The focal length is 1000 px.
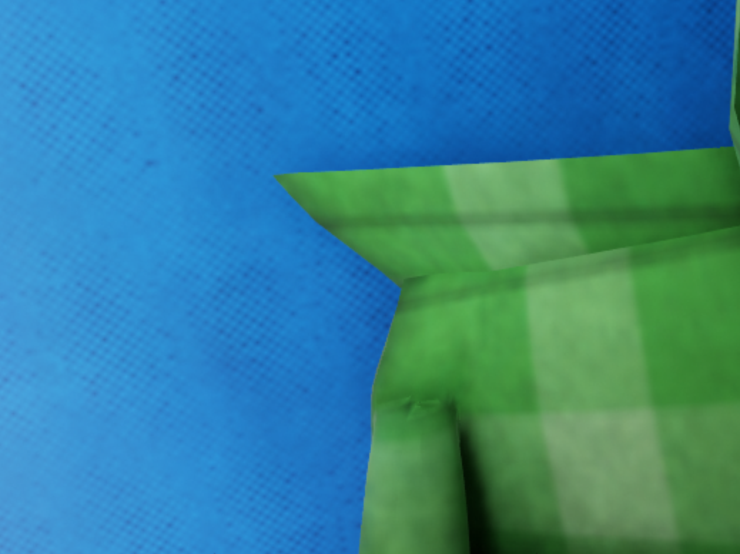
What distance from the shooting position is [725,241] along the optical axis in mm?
100

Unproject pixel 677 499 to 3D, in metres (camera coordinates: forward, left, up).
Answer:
(0.105, -0.033, -0.024)

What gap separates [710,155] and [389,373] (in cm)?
5.0

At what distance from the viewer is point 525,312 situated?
11.8cm

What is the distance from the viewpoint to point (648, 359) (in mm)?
107

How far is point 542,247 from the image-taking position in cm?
11.6

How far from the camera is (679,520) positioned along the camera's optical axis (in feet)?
0.344

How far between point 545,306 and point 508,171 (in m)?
0.017

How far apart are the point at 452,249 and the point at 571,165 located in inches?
0.87

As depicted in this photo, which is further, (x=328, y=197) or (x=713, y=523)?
(x=328, y=197)

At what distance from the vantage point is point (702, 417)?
102 mm

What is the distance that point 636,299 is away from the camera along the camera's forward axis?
0.107 meters

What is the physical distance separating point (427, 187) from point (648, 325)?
0.102ft

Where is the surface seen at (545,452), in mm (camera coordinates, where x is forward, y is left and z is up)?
(117, -21, -21)

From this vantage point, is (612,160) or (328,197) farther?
(328,197)

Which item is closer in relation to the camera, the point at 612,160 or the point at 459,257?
the point at 612,160

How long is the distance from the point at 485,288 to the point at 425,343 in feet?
0.035

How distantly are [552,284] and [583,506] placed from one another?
0.026m

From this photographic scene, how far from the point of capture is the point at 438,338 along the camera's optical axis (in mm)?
126

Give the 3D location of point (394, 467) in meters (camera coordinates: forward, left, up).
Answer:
(0.116, -0.003, -0.022)

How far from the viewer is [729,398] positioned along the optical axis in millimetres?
100
